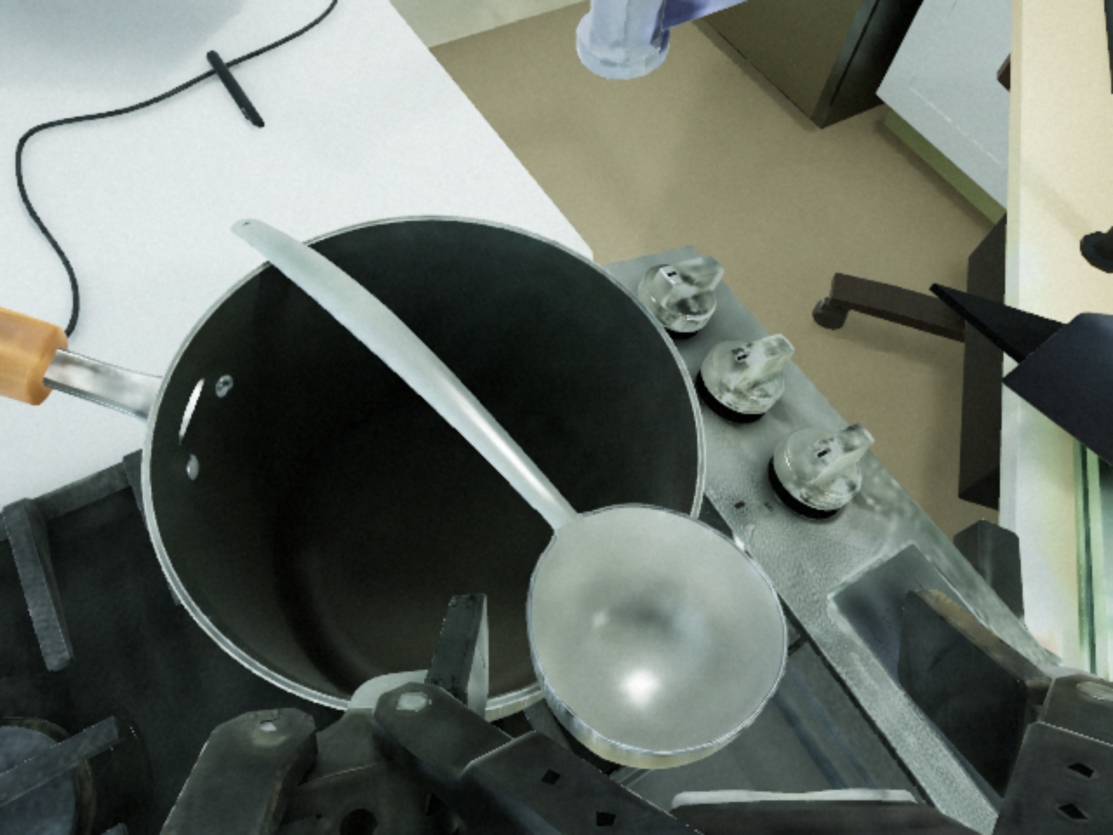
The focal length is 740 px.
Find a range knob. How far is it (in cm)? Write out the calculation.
Pixel: (673, 287)
Endpoints: (676, 262), (689, 332)
Size in pixels = sqrt((689 - 676)**2 + (332 - 262)**2) = 71 px
Actual size ~ 4.5 cm
Depth = focal length * actual size / size in pixels = 740 * 4.5 / 71 = 46.9 cm
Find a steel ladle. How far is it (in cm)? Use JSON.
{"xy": [647, 614], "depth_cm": 22.6}
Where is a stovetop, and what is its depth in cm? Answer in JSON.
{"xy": [26, 526], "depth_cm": 35.8}
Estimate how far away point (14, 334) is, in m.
0.237
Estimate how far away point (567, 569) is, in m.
0.212
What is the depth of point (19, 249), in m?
0.477
